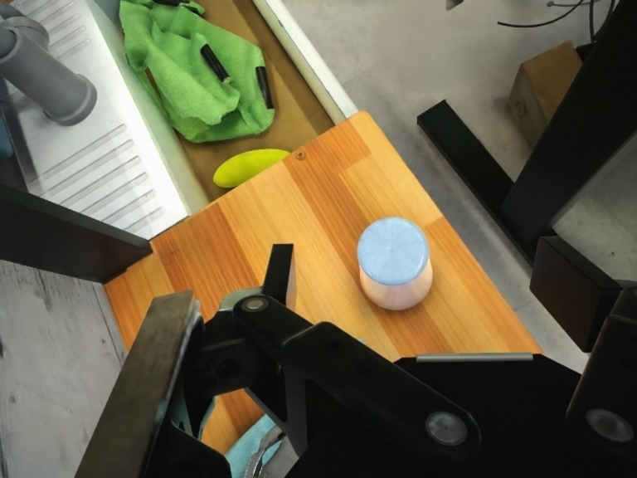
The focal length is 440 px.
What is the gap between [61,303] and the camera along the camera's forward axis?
289 mm

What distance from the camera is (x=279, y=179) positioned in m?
0.338

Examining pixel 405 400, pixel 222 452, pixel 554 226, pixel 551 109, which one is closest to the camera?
pixel 405 400

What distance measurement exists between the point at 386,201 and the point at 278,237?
83 millimetres

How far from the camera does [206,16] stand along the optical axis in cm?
50.9

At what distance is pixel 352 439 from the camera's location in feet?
0.253

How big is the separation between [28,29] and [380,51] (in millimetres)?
806

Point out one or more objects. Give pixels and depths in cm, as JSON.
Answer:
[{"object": "green cloth", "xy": [182, 63], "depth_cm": 48.0}, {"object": "light blue cup", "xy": [390, 255], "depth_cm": 23.7}, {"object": "tap lever", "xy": [8, 14], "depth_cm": 36.5}]

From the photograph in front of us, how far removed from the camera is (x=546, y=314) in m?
0.802

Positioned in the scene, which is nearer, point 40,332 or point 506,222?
point 40,332

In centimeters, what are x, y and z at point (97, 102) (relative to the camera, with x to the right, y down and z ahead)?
(-19.9, -12.3, 39.5)

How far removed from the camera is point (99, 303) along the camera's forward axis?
0.327 m

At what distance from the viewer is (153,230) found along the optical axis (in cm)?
34.8

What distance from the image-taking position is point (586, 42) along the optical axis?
3.040 ft

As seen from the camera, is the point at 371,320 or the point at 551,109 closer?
the point at 371,320

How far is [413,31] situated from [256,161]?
775mm

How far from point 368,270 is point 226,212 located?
0.147 metres

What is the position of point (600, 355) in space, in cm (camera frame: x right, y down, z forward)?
(5.4, 2.2, 8.5)
